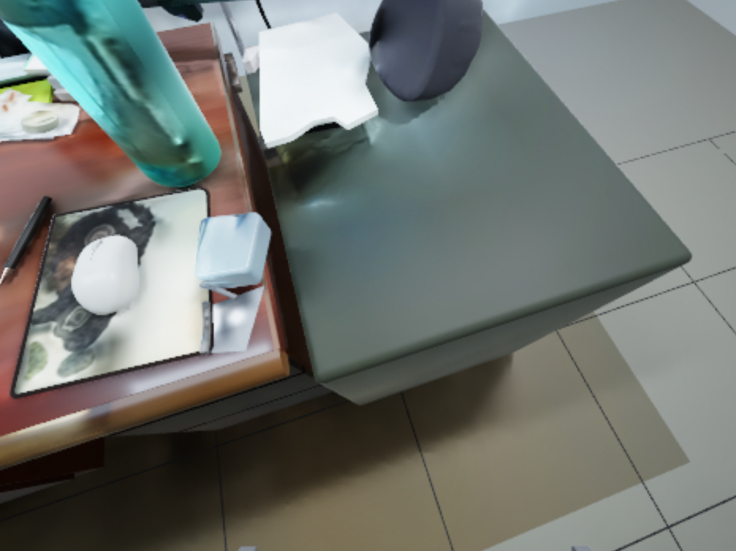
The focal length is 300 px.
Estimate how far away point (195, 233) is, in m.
0.398
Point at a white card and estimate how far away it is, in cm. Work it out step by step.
Pixel: (241, 312)
Edge pixels: (213, 318), (254, 320)
Apparent size = √((254 - 213)² + (320 - 318)²) = 41 px
Actual size ≈ 4.8 cm
Distance = focal length × actual size / apparent size = 300 × 4.8 / 41 = 35.1 cm
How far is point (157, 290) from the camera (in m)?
0.365
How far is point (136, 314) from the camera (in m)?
0.353
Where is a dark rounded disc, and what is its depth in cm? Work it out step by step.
Pixel: (420, 24)
Edge pixels: (378, 9), (474, 56)
Apparent size = √((474 - 378)² + (56 - 9)²) = 107 px
Actual size ≈ 20.3 cm
Distance = focal length × actual size / apparent size = 300 × 20.3 / 107 = 56.9 cm
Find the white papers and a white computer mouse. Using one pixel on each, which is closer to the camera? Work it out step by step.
White papers: at (334, 87), depth ≈ 51.5 cm
White computer mouse: at (114, 262), depth ≈ 34.9 cm
Compare the depths: 34.9 < 51.5
Closer to the camera: white computer mouse
